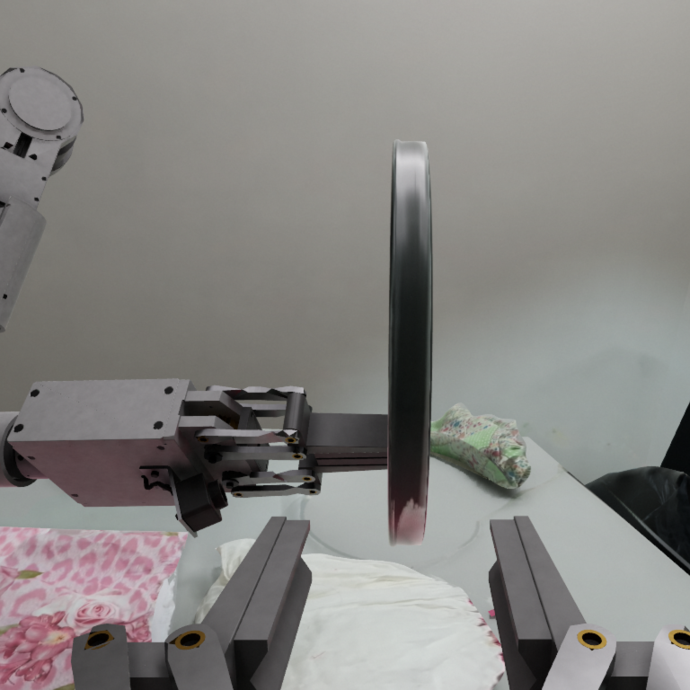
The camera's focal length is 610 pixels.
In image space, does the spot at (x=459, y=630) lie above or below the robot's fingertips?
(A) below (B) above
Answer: (A) below
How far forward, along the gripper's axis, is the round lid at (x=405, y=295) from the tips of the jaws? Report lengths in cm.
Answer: 2.8 centimetres
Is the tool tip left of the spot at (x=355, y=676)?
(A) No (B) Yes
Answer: (A) No
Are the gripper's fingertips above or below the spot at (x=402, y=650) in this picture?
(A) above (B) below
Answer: (A) above
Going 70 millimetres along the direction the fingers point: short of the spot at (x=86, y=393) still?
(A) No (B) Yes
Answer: (B) Yes
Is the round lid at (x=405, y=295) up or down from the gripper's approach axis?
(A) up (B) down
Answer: (A) up
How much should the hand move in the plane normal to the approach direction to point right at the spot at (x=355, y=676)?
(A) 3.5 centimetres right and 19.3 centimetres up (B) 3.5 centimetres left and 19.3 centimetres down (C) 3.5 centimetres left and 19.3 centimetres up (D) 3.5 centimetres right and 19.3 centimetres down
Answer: (B) 3.5 centimetres left and 19.3 centimetres down
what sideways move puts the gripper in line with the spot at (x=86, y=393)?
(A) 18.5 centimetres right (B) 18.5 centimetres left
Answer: (B) 18.5 centimetres left
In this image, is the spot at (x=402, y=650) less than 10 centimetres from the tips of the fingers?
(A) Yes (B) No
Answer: (B) No
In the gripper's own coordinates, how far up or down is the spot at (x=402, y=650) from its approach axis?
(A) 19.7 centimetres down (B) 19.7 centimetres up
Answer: (A) 19.7 centimetres down
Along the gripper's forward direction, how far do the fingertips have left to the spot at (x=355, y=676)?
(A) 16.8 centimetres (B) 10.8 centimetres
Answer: (A) 16.8 centimetres
